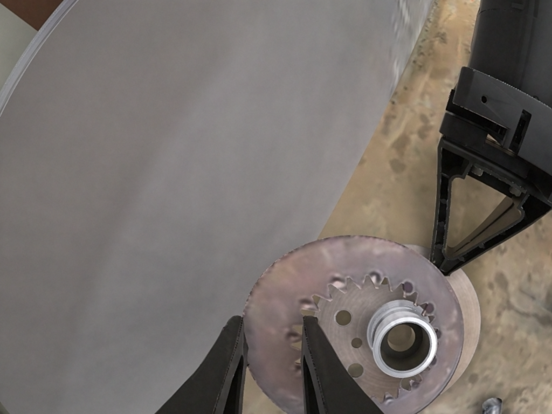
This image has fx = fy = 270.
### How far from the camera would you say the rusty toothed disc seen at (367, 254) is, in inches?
~4.0 in

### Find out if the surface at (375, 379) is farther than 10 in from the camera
no

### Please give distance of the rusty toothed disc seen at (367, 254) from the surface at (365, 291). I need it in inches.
~2.3 in

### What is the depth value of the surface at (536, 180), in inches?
~2.7 in

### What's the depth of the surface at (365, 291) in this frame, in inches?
~5.9 in

